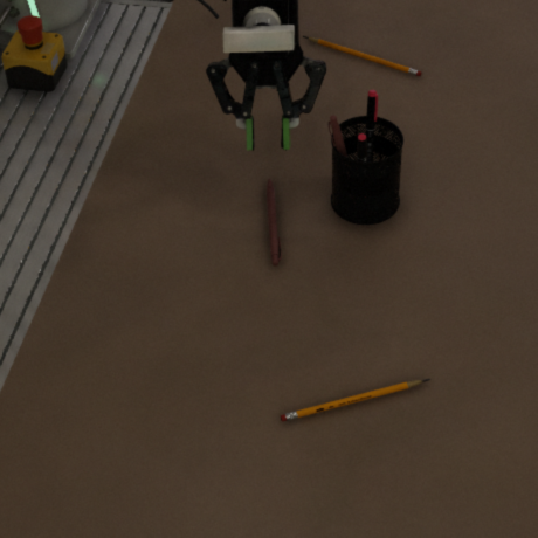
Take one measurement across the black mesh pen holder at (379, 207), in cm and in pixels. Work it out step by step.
True size ≈ 7.9 cm
Edge pixels: (332, 170), (400, 170)
Apparent size = 400 - 332 = 68 px
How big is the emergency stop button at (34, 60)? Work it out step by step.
True size ≈ 9.6 cm
Edge pixels: (21, 88), (48, 32)
Apparent size = √((48 - 21)² + (88 - 32)²) = 62 px
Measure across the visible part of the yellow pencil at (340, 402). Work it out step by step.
True size ≈ 16.2 cm
Edge pixels: (280, 418), (430, 379)
Apparent size = √((430 - 280)² + (418 - 379)²) = 155 px
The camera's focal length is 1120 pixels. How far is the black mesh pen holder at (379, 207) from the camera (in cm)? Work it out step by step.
Depth = focal length · true size / apparent size = 1120 · 7.9 / 68 = 130.1 cm
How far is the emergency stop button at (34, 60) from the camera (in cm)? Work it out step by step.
Depth = focal length · true size / apparent size = 1120 · 9.6 / 62 = 173.4 cm
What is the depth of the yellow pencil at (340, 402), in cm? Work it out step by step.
Depth = focal length · true size / apparent size = 1120 · 16.2 / 155 = 117.1 cm
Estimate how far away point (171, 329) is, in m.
1.233
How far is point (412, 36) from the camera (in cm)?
158.1
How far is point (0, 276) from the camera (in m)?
1.480
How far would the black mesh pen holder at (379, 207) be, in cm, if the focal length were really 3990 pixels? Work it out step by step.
Depth = focal length · true size / apparent size = 3990 · 7.9 / 68 = 463.5 cm
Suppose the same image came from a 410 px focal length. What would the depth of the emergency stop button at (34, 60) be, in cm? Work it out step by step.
Depth = focal length · true size / apparent size = 410 · 9.6 / 62 = 63.5 cm
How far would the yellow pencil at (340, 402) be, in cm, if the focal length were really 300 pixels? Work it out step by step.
Depth = focal length · true size / apparent size = 300 · 16.2 / 155 = 31.4 cm
